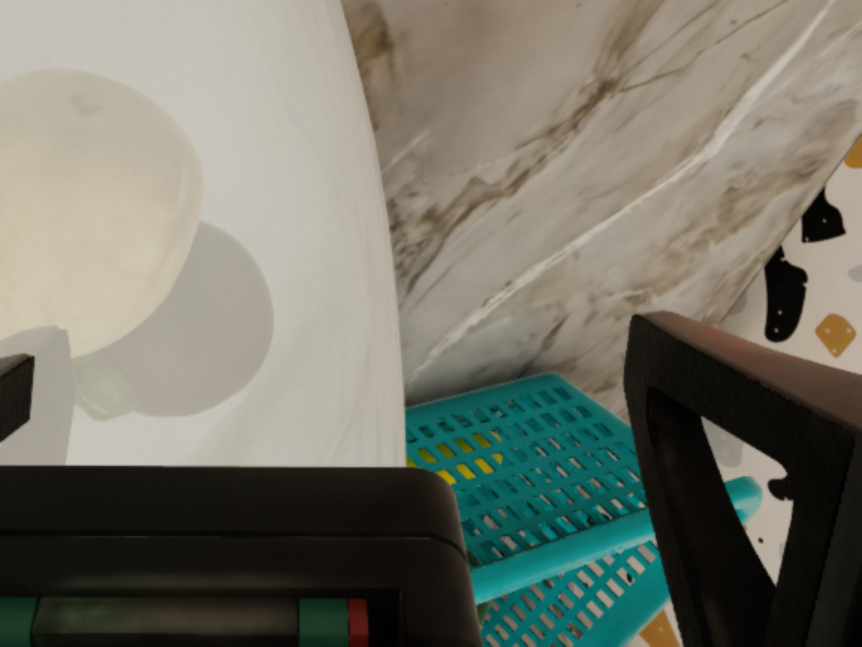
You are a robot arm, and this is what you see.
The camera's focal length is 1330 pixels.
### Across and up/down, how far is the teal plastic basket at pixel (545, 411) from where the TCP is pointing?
108 millimeters to the right, 234 millimeters down.

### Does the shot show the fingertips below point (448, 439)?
No.

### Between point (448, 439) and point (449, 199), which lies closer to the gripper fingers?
Point (449, 199).

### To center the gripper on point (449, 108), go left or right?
Right.

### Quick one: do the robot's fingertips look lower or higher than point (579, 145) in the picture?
Lower.

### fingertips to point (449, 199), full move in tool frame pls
49 millimeters to the right, 98 millimeters down, 273 millimeters forward.

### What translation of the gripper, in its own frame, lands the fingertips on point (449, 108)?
44 millimeters to the right, 55 millimeters down, 248 millimeters forward.

